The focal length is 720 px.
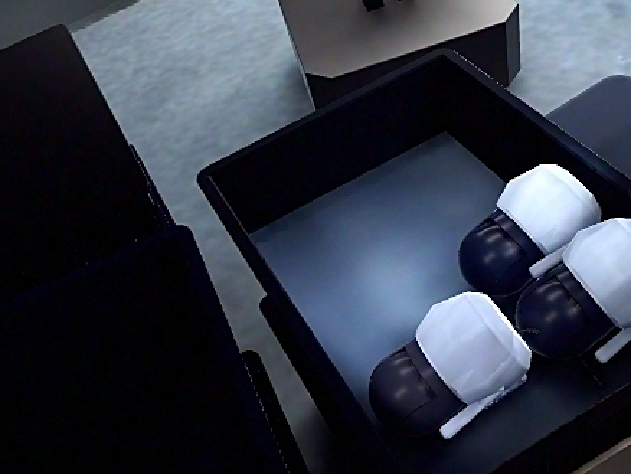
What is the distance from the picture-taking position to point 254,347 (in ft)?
5.508

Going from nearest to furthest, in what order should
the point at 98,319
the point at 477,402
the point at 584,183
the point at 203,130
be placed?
the point at 477,402, the point at 584,183, the point at 98,319, the point at 203,130

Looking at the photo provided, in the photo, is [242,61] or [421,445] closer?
[421,445]

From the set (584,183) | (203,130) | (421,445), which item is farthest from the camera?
(203,130)

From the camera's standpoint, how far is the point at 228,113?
7.695 feet

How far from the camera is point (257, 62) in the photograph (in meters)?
2.508

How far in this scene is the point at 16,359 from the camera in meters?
1.055

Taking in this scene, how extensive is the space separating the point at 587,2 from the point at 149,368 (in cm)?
186.6

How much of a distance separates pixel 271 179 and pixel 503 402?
50.7 centimetres

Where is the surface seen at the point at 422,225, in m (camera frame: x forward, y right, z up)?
(1.110, 0.166, 0.018)

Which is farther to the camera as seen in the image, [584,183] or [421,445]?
[584,183]

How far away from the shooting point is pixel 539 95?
2040 millimetres

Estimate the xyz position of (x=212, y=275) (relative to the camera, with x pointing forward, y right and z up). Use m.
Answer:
(1.870, -0.266, -0.101)

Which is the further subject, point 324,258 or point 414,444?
point 324,258

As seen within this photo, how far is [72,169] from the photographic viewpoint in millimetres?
1184

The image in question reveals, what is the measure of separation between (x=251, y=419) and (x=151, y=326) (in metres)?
0.373

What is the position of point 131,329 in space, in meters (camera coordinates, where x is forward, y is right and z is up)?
(1.098, -0.279, -0.140)

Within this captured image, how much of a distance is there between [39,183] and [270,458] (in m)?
0.664

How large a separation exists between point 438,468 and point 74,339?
56.7 cm

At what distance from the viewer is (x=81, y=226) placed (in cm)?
108.8

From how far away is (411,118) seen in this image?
3.966 ft

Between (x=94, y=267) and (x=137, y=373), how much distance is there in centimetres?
22.7

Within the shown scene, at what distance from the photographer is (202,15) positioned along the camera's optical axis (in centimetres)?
282.8
